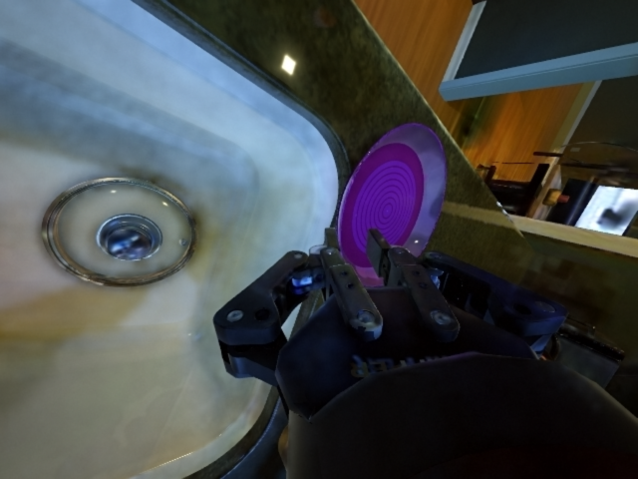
From where the camera stands, is the point at (x=252, y=368) or the point at (x=138, y=3) closer? Tell me briefly.
The point at (x=252, y=368).
between the point at (x=493, y=335) and the point at (x=339, y=266) which is further from camera
Tell me briefly.
The point at (x=339, y=266).
Measured from the camera, is the point at (x=196, y=29) farther than the point at (x=252, y=305)? (yes/no)
yes
What depth does the camera see the point at (x=319, y=127) at? Answer in a sentence.
It's 19.2 centimeters away.
Say how far the point at (x=196, y=29) is from the point at (x=493, y=335). Tell me briefly.
20.1 centimeters
